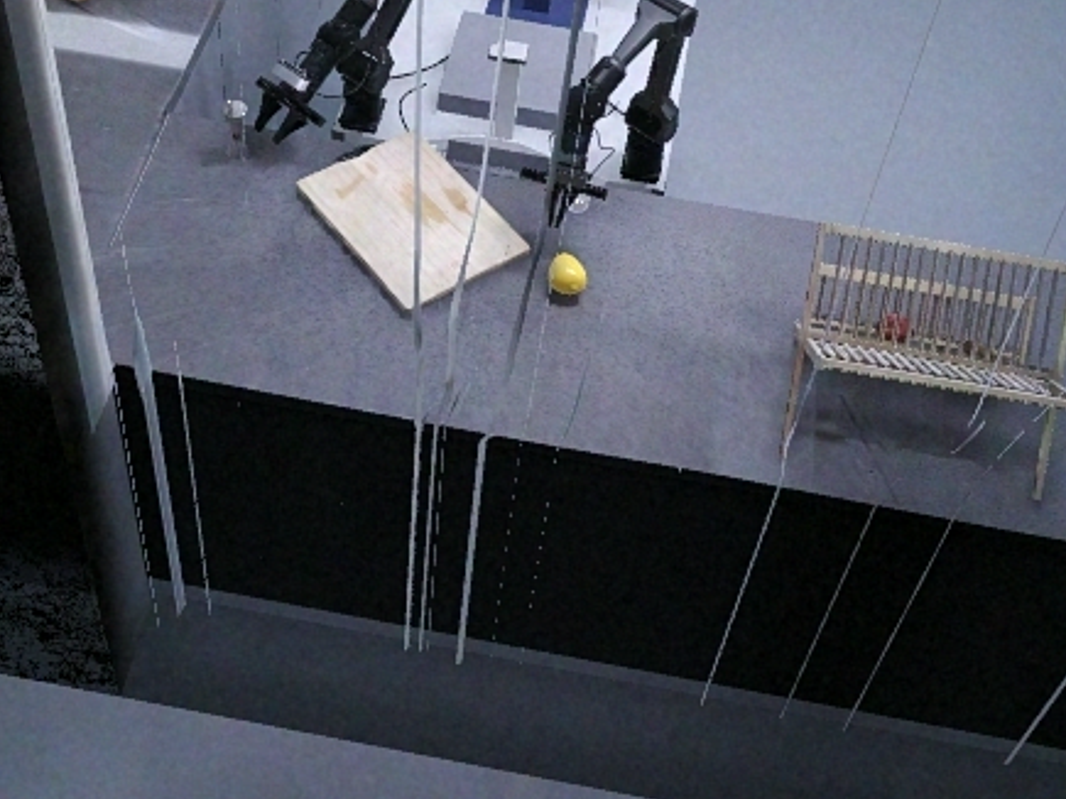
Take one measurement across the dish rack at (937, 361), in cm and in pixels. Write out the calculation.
Actual size ≈ 44.9 cm
Edge pixels: (794, 337), (1060, 382)
Size in the image = sqrt((1060 - 794)^2 + (382 - 337)^2) = 270 px
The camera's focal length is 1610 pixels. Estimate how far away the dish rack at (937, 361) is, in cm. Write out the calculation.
Distance from the camera = focal length * actual size / size in the image = 1610 * 44.9 / 270 = 267.7 cm
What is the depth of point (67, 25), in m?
3.31
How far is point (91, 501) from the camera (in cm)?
278.0
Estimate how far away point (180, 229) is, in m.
2.97
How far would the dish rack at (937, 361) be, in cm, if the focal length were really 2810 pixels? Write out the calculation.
Distance from the camera = focal length * actual size / size in the image = 2810 * 44.9 / 270 = 467.3 cm
